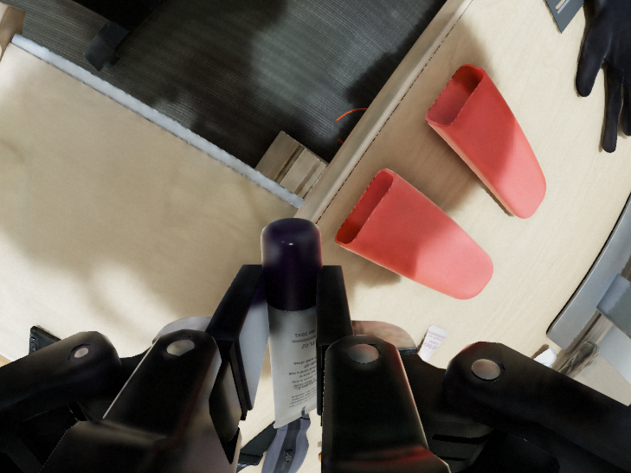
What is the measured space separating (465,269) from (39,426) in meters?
0.198

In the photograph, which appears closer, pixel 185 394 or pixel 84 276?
pixel 185 394

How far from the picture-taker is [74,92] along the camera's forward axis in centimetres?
14.0

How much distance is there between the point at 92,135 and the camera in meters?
0.156

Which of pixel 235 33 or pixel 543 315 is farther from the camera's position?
pixel 235 33

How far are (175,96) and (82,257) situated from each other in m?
0.708

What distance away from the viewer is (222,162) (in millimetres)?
192

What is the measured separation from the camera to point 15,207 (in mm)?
154

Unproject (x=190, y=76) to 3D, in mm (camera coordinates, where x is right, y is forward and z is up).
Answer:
(-351, 710, 449)

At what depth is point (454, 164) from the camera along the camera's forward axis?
0.155m

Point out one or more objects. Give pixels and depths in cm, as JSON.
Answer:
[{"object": "computer monitor", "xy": [620, 248], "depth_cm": 27.5}, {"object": "red case", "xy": [401, 220], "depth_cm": 13.9}]

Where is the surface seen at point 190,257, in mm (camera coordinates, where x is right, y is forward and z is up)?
(-95, 215, -16)

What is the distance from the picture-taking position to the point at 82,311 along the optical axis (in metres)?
0.208

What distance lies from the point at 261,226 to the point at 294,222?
144 millimetres

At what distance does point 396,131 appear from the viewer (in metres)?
0.139

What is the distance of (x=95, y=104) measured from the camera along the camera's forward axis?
0.148 meters

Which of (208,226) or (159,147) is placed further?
(208,226)

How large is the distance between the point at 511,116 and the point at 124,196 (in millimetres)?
250
